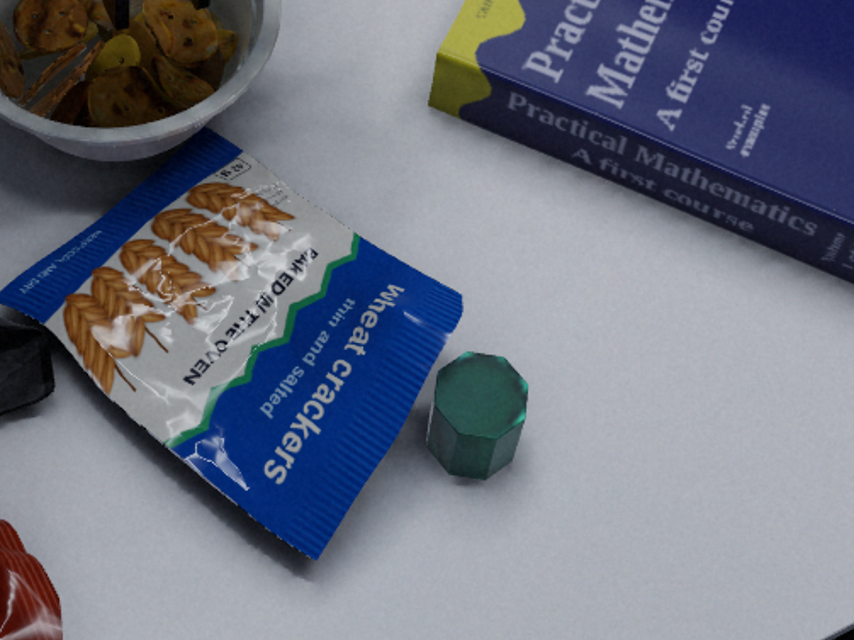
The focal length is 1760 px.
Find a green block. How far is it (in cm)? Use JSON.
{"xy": [479, 435], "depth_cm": 71.1}
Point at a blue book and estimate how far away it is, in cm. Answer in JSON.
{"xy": [853, 78], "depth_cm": 80.8}
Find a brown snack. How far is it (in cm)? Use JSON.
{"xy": [206, 48], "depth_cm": 83.1}
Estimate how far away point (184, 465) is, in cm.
74.6
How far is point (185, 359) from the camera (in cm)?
75.1
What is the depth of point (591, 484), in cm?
74.1
